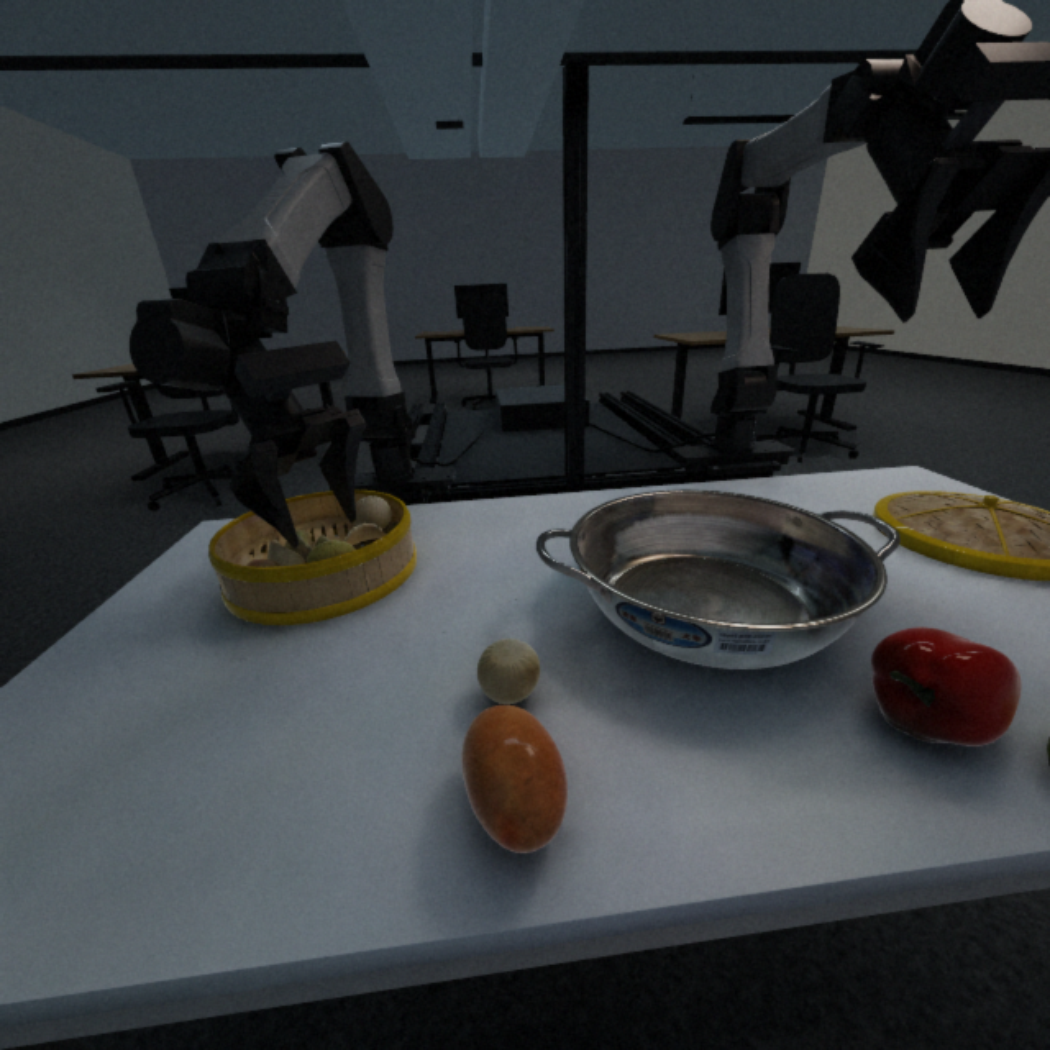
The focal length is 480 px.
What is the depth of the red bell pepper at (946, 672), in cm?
33.4
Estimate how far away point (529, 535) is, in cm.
66.4
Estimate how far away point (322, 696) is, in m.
0.405
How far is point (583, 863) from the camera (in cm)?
27.7
